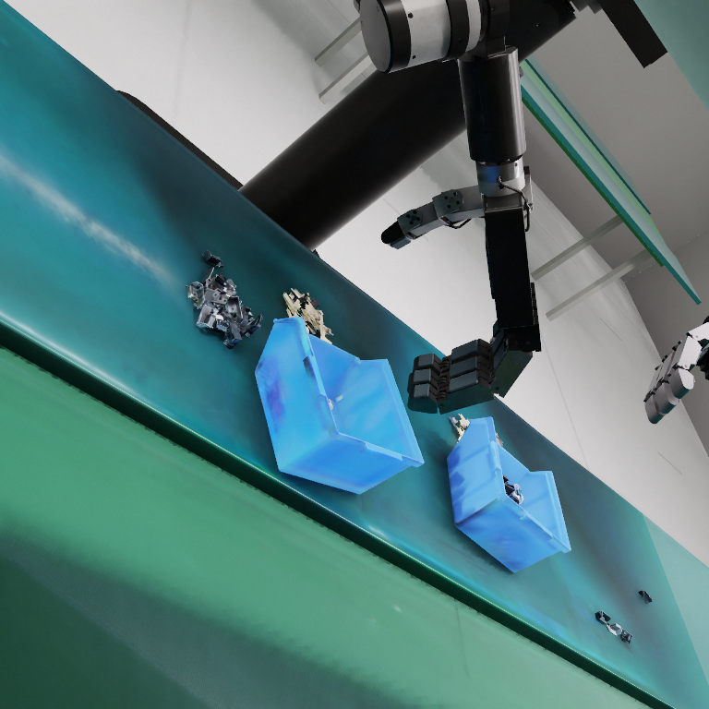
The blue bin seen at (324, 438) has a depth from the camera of 0.663 meters.
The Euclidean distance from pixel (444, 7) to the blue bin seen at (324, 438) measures 0.348 meters.
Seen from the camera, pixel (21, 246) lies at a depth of 0.598 meters.
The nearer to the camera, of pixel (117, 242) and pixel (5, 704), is pixel (5, 704).
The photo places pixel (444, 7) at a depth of 0.668 meters.
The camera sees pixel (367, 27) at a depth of 0.699 meters.
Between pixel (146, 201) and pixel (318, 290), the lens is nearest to pixel (146, 201).
